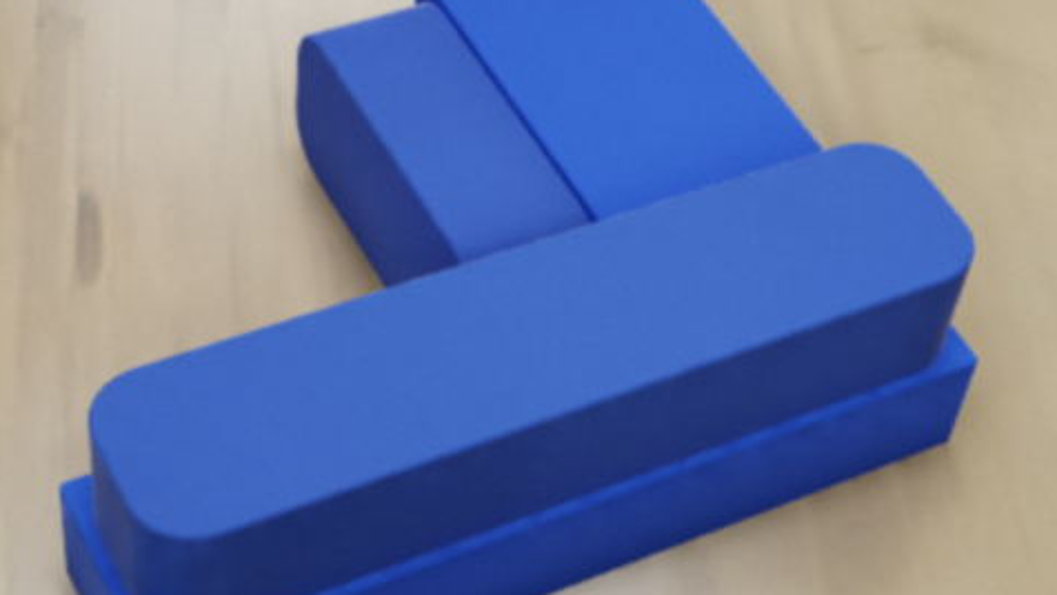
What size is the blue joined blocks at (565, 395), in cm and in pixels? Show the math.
Real size ≈ 12.9 cm
Endpoints: (73, 584), (972, 239)
Apparent size = √((972 − 73)² + (584 − 239)²) = 963 px
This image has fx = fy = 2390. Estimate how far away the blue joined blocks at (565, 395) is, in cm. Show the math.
Distance from the camera = focal length × real size ÷ apparent size = 2390 × 12.9 ÷ 963 = 32.0 cm
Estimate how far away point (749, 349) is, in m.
0.314
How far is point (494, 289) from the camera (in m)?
0.315
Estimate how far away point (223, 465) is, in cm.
29.1
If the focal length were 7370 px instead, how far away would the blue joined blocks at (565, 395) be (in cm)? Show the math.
Distance from the camera = focal length × real size ÷ apparent size = 7370 × 12.9 ÷ 963 = 98.7 cm
